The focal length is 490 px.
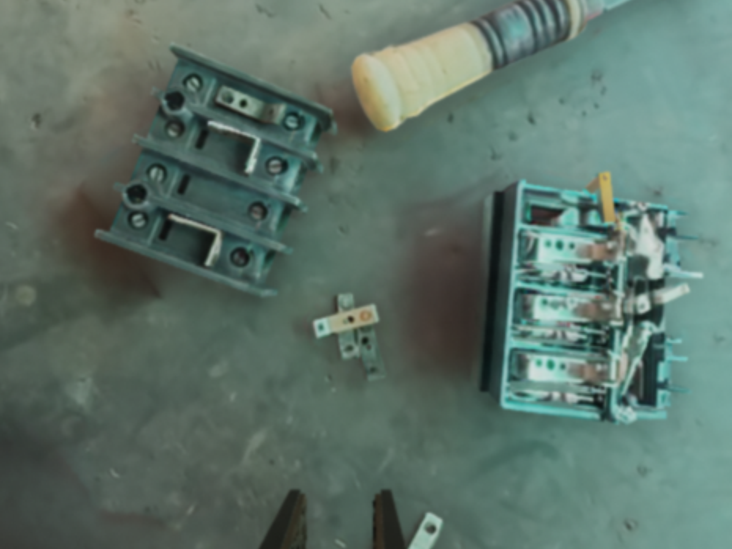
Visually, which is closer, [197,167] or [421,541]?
[197,167]

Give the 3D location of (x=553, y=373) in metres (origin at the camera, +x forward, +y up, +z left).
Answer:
(0.187, -0.036, -0.069)

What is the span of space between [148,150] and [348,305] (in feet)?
0.359

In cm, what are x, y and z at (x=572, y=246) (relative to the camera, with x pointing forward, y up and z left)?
(18.6, 1.2, -7.8)

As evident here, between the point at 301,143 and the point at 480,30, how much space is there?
0.297ft

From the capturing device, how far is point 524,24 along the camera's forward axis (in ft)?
0.661

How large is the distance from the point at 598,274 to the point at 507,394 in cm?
6.0

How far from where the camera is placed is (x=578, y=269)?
7.70 inches

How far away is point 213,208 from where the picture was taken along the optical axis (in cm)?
20.8

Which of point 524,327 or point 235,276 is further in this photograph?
point 235,276

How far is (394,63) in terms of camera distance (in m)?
0.198

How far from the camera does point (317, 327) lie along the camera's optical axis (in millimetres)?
228

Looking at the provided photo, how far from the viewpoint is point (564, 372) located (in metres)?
0.186

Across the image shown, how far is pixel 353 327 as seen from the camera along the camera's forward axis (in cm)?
22.7

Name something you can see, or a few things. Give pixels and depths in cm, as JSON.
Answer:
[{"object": "dark ribbed terminal block", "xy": [255, 206], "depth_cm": 20.9}]

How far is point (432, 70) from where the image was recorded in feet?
0.658

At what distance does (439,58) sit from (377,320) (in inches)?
4.59
